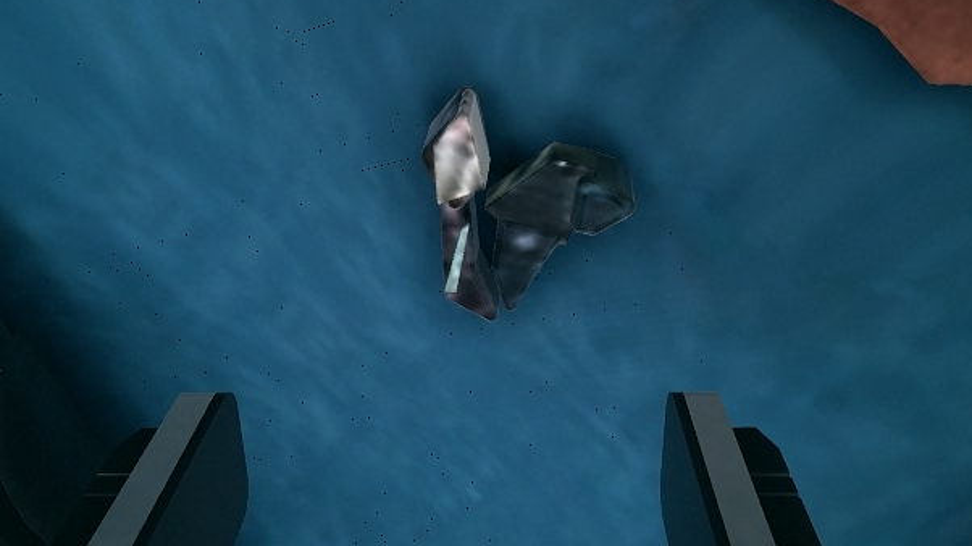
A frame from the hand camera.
how far in front of the tool tip is the small clip at (523, 196), along the approach

3.5 in

fingertips to the spot at pixel (698, 168), full move in tool frame pls

right: 2.1 in, up: 0.3 in, forward: 4.0 in

How much should the hand move in the plane normal to the approach direction to point right at the small clip at (523, 196)?

right: 0.4 in, up: 0.2 in

For alignment with the spot at pixel (641, 81), how should the TCP move across and up or down in its own frame?

right: 1.5 in, up: 1.1 in

Operator question: is the spot at pixel (787, 222) to the gripper's left in this view?

no

How far must the end effector move forward until its tips are level with the spot at pixel (787, 222)?

4.0 in

How far does the arm still need to advance before the fingertips are even with the spot at pixel (641, 81)?

4.0 in

